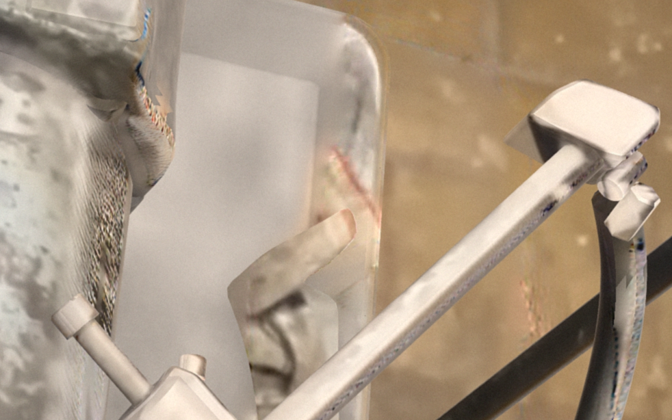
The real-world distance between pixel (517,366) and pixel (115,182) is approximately 35.0 cm.
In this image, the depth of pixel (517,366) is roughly 119.3 cm.
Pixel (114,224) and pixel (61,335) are 7.8 cm apart.
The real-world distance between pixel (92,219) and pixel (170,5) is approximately 10.1 cm.
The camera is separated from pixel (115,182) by 91.2 cm.
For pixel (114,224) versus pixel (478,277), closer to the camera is pixel (478,277).
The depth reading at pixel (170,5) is 92.4 cm.
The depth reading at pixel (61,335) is 85.0 cm.
